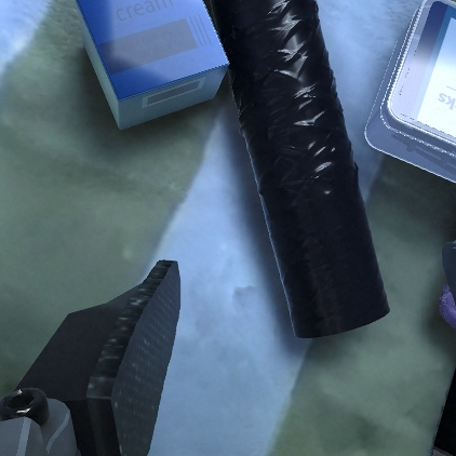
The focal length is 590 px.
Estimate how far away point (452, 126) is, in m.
0.21
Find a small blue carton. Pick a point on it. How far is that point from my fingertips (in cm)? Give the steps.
Where the fingertips would meet: at (308, 268), depth ≈ 13.8 cm
Small blue carton: at (120, 30), depth ≈ 18.1 cm
Forward = object depth - fingertip depth = 18.1 - 13.8 = 4.3 cm
Right of the fingertips ≈ -5.6 cm
Down from the fingertips ≈ -7.0 cm
Total distance = √(forward² + right² + down²) = √(4.3² + (-5.6)² + (-7.0)²) = 9.9 cm
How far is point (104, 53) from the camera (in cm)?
17.9
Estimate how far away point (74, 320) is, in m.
0.10
